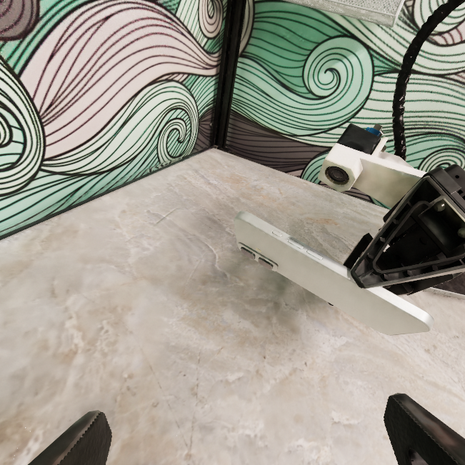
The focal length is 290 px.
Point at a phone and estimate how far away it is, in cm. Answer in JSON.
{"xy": [388, 317], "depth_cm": 19.6}
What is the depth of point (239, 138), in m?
0.701
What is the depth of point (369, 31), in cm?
50.8
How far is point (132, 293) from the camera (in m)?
0.285
